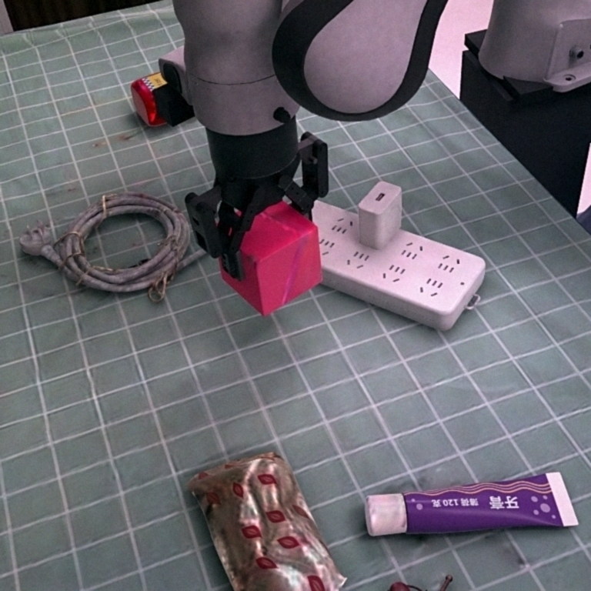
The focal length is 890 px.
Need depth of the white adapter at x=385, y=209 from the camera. I'd say 0.911m.
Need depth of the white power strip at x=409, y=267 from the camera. I'd say 0.919m.
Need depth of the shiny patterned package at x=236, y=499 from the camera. I'd say 0.733m.
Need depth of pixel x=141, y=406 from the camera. I'd say 0.853m.
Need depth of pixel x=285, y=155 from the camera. I'd say 0.726m.
